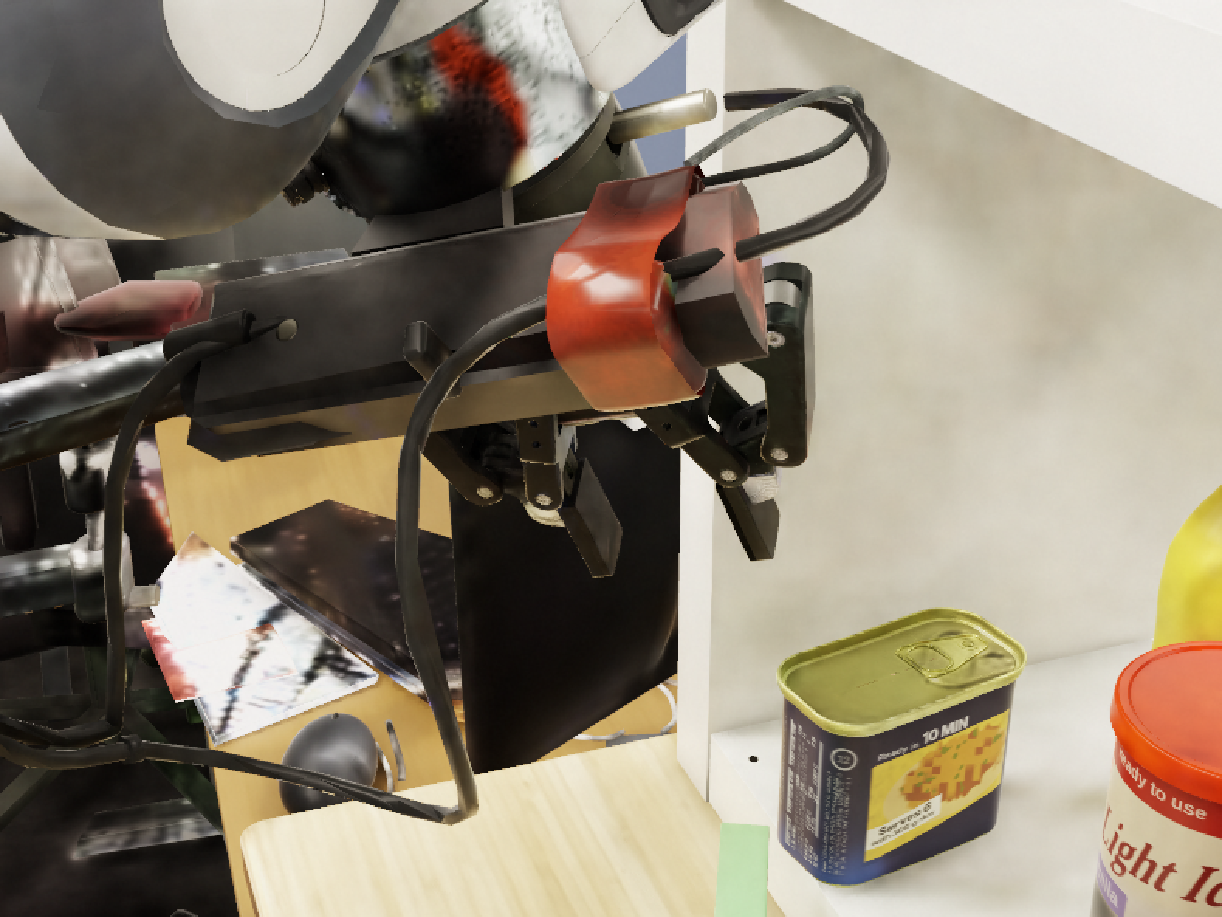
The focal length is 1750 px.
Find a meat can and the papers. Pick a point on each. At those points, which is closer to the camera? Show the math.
Meat can: at (933, 685), depth ≈ 68.6 cm
Papers: at (209, 581), depth ≈ 157.5 cm
Compare the depths: 68.6 < 157.5
Closer to the camera: meat can
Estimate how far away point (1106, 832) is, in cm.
63.6
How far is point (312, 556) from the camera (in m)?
1.550
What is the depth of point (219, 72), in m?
0.321
